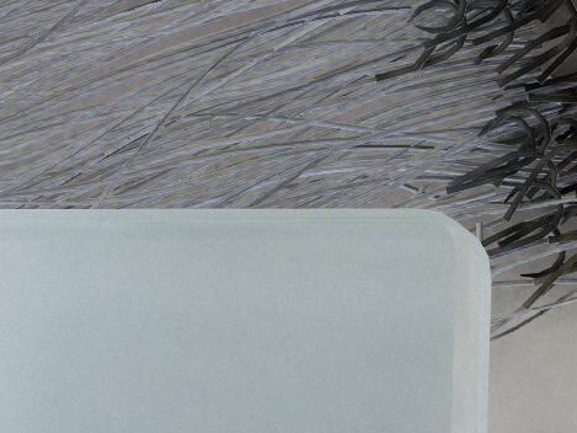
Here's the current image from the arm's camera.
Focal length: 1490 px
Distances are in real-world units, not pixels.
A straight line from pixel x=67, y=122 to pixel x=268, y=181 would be 3.2 centimeters long.
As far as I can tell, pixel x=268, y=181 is 22.5 centimeters from the camera.
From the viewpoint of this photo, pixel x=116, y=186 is 22.4 centimeters away.
